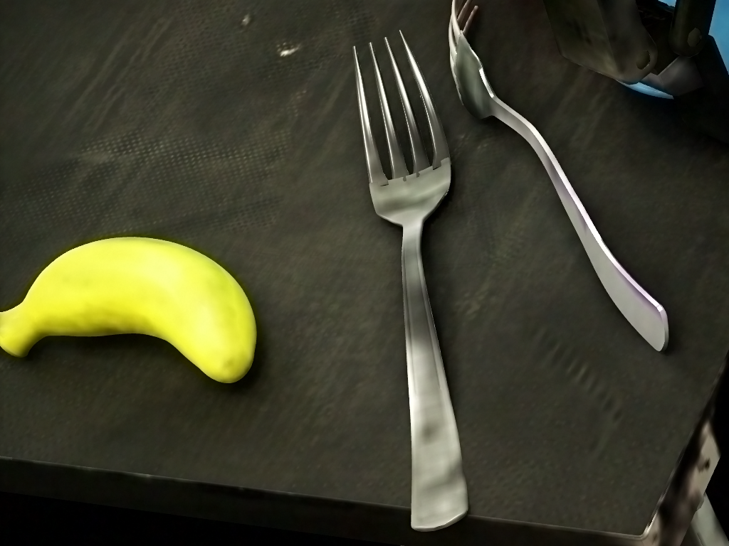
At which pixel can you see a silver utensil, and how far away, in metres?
(638, 303), 0.703 metres

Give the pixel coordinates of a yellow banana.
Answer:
(142, 287)

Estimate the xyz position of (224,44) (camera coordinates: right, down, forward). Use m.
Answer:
(-0.048, -0.078, 0.891)

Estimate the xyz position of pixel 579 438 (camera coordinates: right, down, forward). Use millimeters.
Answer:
(57, 44, 692)

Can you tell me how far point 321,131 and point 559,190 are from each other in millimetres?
109

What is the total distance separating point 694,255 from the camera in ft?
2.38

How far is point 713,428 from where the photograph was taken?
687mm

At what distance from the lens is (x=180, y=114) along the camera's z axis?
871 mm

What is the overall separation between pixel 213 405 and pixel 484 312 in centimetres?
8.4

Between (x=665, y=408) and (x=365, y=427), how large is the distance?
8.8 centimetres

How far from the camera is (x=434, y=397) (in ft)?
2.36

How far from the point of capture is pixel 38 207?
2.835 ft

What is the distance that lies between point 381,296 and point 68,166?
157 mm

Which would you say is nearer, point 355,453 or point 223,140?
point 355,453

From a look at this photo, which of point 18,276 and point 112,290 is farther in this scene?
point 18,276

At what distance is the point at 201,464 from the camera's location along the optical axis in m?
0.74

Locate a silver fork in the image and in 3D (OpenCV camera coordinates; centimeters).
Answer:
(428, 399), at (1.8, 3.5, 72.1)

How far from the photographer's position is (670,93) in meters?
0.73

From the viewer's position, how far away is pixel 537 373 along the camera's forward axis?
2.348ft

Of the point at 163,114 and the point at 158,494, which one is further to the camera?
the point at 163,114
